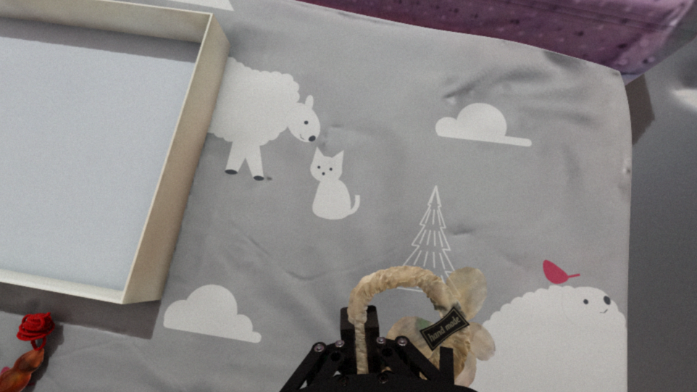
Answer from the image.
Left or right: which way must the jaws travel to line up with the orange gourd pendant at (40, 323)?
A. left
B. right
A
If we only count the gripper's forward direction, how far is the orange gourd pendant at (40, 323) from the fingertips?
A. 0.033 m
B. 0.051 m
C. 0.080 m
A
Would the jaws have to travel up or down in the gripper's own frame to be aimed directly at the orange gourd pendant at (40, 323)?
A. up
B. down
B
